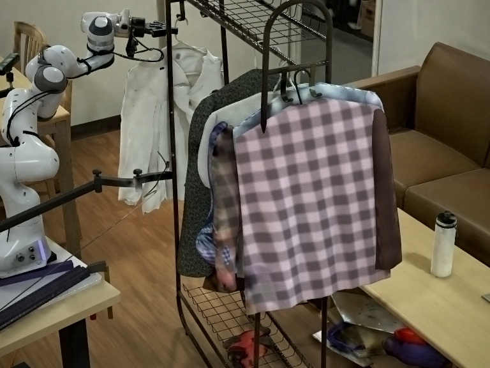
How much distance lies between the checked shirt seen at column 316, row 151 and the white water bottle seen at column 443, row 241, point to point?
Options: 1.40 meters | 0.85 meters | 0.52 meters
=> 0.85 meters
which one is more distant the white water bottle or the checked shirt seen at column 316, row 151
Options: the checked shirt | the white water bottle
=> the white water bottle
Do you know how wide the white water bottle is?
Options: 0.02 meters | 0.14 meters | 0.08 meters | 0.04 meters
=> 0.08 meters
